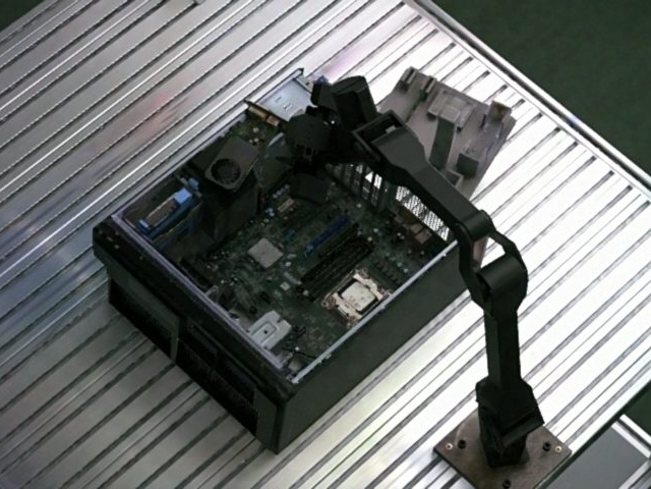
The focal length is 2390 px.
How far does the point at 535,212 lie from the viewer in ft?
12.977

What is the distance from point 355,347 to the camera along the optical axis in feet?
11.804

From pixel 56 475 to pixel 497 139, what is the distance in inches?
37.65

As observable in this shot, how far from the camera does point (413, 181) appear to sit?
345.1 centimetres

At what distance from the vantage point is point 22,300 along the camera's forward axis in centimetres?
376.6

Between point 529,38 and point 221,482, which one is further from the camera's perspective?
point 529,38

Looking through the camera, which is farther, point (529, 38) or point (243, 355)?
point (529, 38)

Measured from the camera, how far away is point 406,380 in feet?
12.303

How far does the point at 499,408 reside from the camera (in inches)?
139.89

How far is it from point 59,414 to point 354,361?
0.460 m

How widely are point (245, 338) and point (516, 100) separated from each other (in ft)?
2.520

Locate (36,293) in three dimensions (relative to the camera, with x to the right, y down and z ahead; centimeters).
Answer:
(-45.9, 7.8, 378.7)

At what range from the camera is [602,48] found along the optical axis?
17.026 feet

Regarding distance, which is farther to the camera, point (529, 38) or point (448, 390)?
point (529, 38)

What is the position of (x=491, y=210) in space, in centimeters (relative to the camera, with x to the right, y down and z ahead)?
(27.4, -5.6, 393.5)

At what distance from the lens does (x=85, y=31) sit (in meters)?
4.057

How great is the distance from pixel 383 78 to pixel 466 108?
152 millimetres
